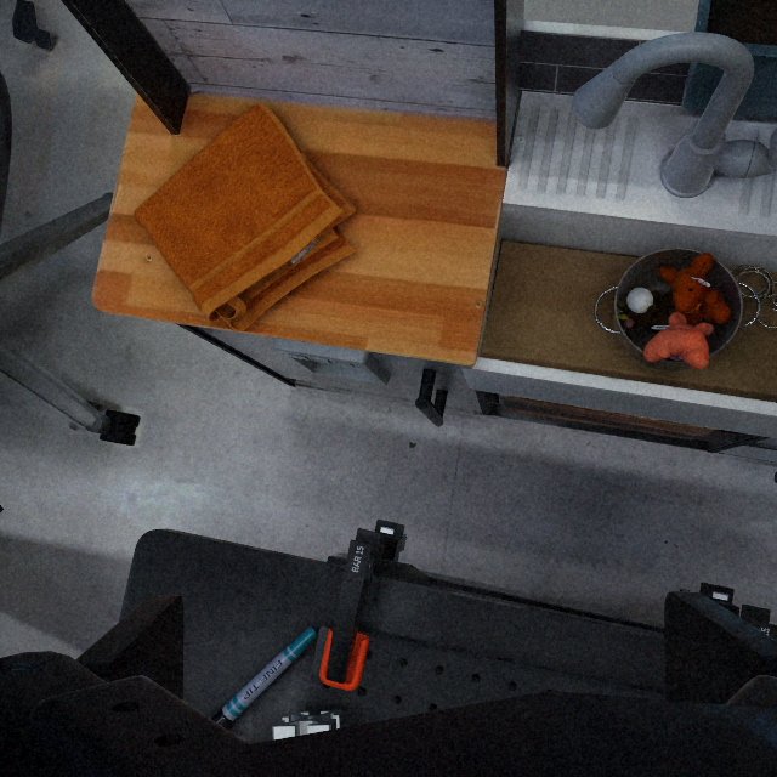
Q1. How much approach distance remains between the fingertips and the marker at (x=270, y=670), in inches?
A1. About 16.1 inches.

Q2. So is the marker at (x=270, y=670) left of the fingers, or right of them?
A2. Left.

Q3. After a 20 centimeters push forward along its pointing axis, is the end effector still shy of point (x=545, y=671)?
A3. Yes.

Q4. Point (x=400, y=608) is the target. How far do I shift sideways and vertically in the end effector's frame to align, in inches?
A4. Right: 0.1 inches and down: 4.3 inches.

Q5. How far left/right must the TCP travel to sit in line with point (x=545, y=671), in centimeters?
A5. Right: 10.1 centimeters.

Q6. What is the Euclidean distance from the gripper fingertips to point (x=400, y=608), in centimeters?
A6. About 42.8 centimeters.

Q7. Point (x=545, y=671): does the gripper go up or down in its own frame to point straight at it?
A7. Down.

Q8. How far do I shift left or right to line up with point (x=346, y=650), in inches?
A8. Left: 1.4 inches.

